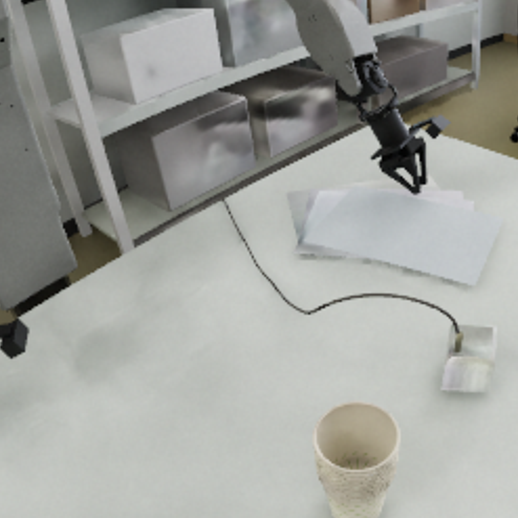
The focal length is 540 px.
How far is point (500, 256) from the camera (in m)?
0.824
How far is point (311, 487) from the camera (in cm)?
55.8
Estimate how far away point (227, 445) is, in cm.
61.2
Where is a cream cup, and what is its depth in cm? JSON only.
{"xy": [361, 466], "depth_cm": 51.3}
